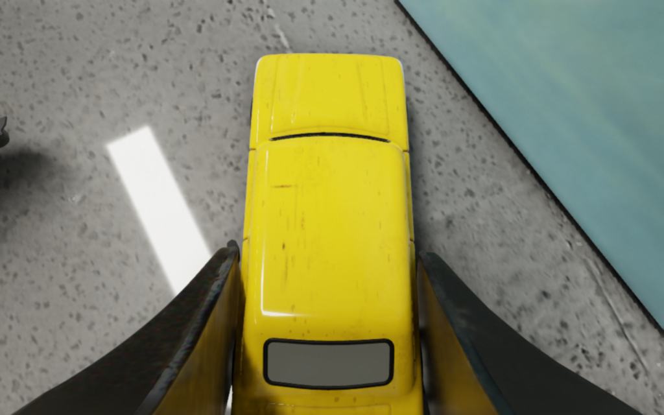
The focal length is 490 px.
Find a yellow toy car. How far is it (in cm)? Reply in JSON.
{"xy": [336, 224], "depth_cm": 10.2}
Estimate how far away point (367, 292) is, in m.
0.097
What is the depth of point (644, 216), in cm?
11.4
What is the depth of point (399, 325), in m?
0.096
